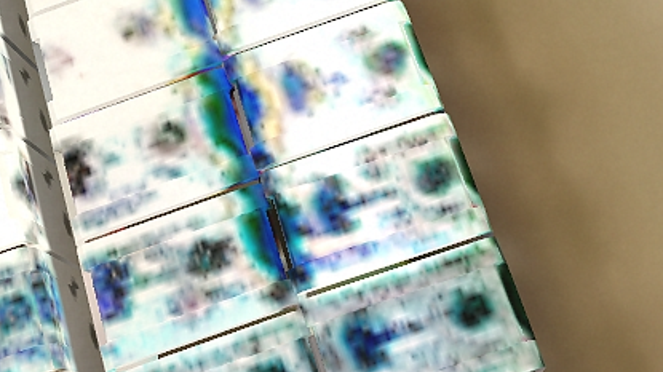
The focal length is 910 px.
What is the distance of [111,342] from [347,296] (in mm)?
38

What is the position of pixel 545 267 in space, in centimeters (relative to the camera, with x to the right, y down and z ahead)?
(4.0, 1.5, 17.1)

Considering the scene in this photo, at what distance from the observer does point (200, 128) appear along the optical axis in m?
0.156

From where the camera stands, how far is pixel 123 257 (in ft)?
0.493

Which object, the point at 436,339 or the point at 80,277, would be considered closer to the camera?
the point at 436,339

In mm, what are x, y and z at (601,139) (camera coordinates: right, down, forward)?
(53, -9, 177)

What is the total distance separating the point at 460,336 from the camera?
0.139 metres

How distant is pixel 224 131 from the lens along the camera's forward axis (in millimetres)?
155

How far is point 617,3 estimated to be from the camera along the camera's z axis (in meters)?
0.186

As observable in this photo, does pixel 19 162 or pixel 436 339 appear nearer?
pixel 436 339

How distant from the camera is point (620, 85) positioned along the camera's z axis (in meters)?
0.180

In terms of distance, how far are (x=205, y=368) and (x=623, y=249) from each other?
0.081 meters

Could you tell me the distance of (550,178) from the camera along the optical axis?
0.176 metres

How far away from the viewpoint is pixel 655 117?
6.98 inches

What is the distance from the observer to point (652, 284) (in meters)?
0.167

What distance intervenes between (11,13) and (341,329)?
0.322 ft

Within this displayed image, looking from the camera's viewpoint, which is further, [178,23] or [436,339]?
[178,23]

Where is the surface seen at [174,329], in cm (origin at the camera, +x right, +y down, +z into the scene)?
(-2.5, 2.3, 14.5)

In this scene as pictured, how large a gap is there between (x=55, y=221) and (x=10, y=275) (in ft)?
0.064

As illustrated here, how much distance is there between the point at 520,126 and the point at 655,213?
1.21 inches
